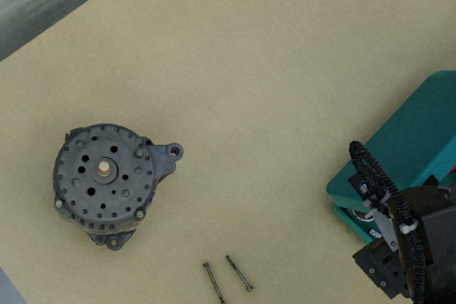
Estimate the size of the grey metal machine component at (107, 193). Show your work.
Real span ~ 13.4 cm
Opposite edges: (96, 230), (128, 128)
Apparent span = sqrt((128 - 96)**2 + (230 - 128)**2) = 107 px
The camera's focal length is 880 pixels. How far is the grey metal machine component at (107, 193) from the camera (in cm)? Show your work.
Distance = focal length * real span / apparent span = 880 * 13.4 / 107 = 110.2 cm
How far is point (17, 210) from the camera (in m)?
1.225
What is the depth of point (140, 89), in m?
1.283
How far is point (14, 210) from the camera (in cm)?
122.5
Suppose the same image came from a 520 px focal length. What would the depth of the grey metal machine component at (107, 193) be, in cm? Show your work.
Distance = focal length * real span / apparent span = 520 * 13.4 / 107 = 65.1 cm
